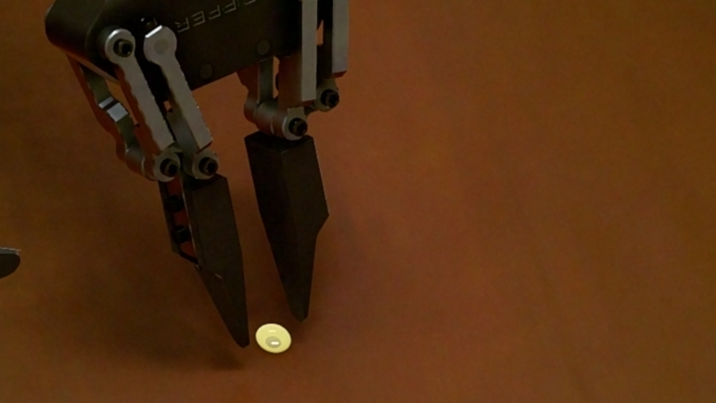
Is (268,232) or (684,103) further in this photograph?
(684,103)

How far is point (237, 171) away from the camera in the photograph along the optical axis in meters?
1.24

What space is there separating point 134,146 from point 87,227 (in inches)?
3.47

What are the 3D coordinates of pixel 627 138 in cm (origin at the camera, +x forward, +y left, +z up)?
(125.9, -8.8, 2.0)

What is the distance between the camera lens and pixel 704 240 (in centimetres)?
122.6

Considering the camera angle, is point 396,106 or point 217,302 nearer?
point 217,302

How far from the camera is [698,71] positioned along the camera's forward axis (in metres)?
1.28

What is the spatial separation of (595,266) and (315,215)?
0.342ft

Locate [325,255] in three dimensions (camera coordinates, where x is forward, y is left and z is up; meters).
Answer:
(1.211, 0.010, -0.017)

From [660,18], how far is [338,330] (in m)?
0.19

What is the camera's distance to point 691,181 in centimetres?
124.5

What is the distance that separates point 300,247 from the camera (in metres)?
1.16

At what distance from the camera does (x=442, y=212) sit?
122.9cm

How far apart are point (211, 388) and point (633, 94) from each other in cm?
19.6

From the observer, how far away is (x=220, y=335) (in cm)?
118.3

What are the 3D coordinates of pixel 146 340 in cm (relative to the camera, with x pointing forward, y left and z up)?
(118.0, 6.5, -4.2)

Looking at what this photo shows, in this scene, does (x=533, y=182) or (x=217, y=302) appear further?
(x=533, y=182)

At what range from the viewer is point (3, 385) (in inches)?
45.76

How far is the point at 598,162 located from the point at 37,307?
0.19 meters

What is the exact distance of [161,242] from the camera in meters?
1.21

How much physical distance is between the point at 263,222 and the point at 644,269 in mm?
126
